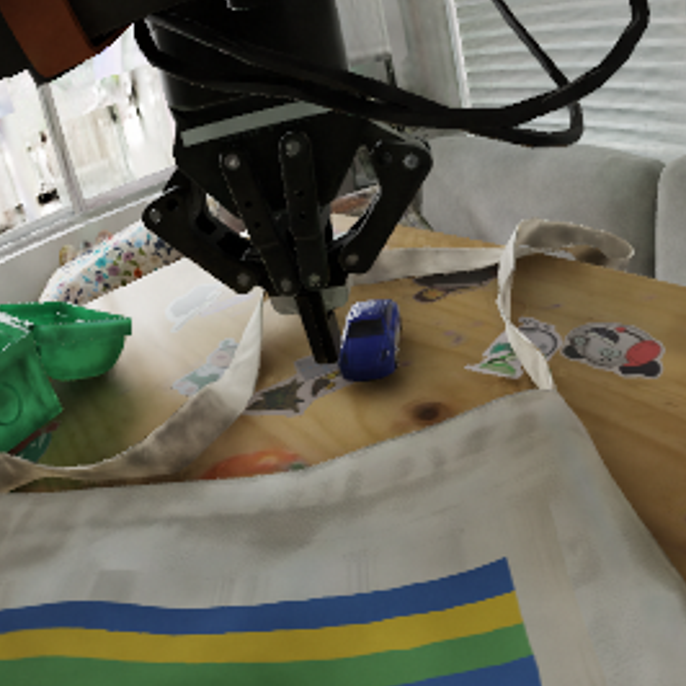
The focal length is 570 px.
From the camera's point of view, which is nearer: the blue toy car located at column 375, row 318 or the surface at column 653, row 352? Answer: In the depth comparison of the blue toy car located at column 375, row 318 and the surface at column 653, row 352, the closer one is the surface at column 653, row 352.
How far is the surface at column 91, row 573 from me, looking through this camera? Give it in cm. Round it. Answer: The depth of the surface at column 91, row 573 is 21 cm.
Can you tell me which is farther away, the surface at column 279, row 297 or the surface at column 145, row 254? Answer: Between the surface at column 279, row 297 and the surface at column 145, row 254, the more distant from the lens is the surface at column 145, row 254.
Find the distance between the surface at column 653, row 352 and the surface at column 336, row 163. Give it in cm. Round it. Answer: The surface at column 653, row 352 and the surface at column 336, row 163 are 19 cm apart.
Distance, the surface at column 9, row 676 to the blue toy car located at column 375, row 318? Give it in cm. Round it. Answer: Measured point to point, the surface at column 9, row 676 and the blue toy car located at column 375, row 318 are 26 cm apart.
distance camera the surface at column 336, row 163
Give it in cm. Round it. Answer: The photo places the surface at column 336, row 163 at a depth of 21 cm.
